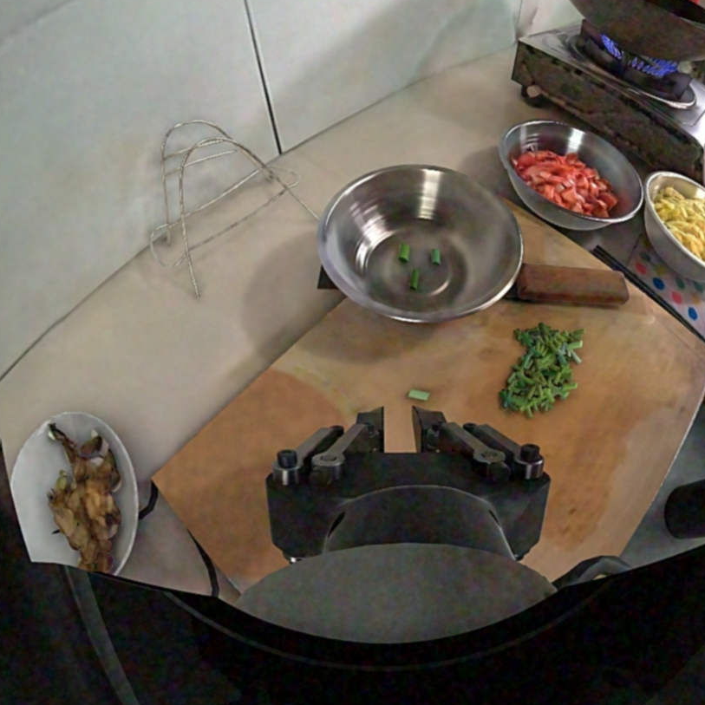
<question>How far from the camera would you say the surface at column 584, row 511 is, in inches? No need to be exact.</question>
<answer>~10 inches.</answer>
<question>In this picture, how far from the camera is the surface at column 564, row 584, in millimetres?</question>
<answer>~74 millimetres.</answer>
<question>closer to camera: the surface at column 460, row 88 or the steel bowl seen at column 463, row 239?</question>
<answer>The steel bowl seen at column 463, row 239.</answer>
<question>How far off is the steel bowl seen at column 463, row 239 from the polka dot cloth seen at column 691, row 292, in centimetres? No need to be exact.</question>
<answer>~29 centimetres.</answer>
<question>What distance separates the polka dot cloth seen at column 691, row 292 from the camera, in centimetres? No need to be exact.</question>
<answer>~35 centimetres.</answer>
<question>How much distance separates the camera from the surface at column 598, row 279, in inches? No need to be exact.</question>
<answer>~12 inches.</answer>
